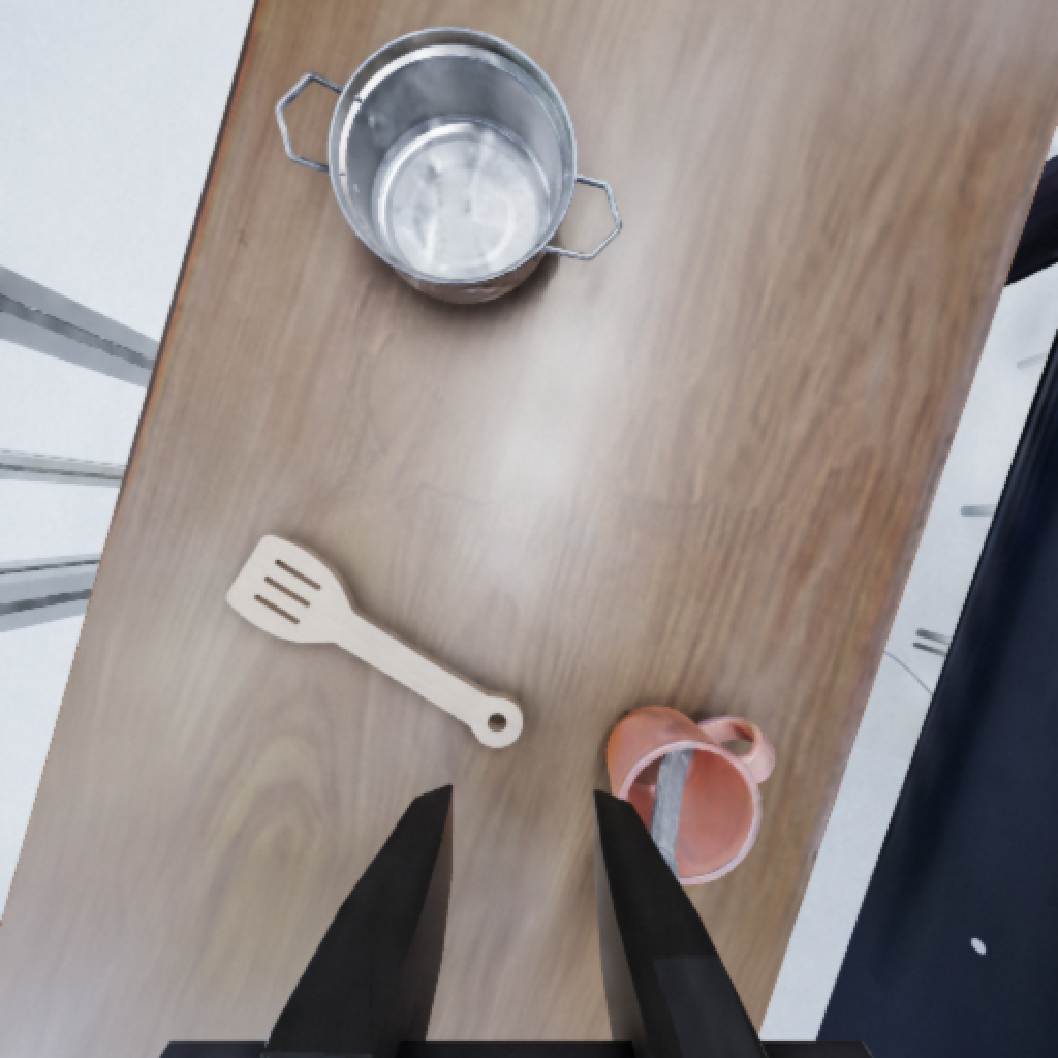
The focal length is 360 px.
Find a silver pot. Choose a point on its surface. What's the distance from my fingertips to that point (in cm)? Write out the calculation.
Where the fingertips would meet: pixel (521, 834), depth ≈ 8.8 cm
Silver pot: pixel (410, 168), depth ≈ 17.3 cm
Ahead = object depth − fingertip depth = 17.3 − 8.8 = 8.5 cm
Right of the fingertips ≈ -5.5 cm
Down from the fingertips ≈ -24.6 cm
Straight-line distance = √(ahead² + right² + down²) = √(8.5² + (-5.5)² + (-24.6)²) = 26.6 cm
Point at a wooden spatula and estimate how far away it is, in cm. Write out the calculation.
Location: (298, 604)
Opposite edges: (243, 566), (522, 711)
Span in pixels = √((522 − 243)² + (711 − 566)²) = 314 px
Actual span ≈ 14.9 cm
Distance = focal length × actual span / span in pixels = 360 × 14.9 / 314 = 17.1 cm
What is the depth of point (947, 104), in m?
0.182
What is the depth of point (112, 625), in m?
0.179
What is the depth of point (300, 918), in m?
0.187
